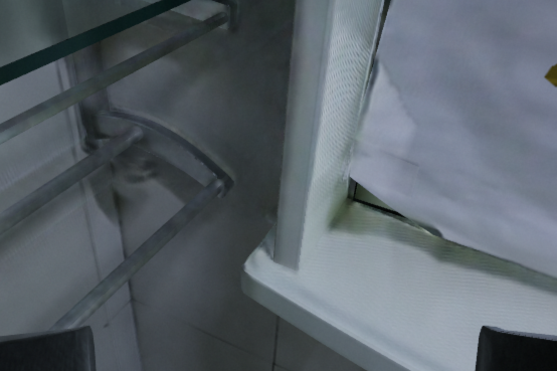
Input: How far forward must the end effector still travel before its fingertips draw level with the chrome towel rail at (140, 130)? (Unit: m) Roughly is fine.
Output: 0.35 metres
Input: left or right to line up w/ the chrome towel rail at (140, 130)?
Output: Left
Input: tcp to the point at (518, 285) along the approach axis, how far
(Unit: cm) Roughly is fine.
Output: 22 centimetres
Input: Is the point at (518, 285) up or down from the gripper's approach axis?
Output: Down
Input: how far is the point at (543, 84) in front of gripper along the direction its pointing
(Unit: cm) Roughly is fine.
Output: 19 centimetres
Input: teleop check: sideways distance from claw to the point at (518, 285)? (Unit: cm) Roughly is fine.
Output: Right by 16 centimetres
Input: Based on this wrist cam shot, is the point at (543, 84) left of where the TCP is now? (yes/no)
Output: No
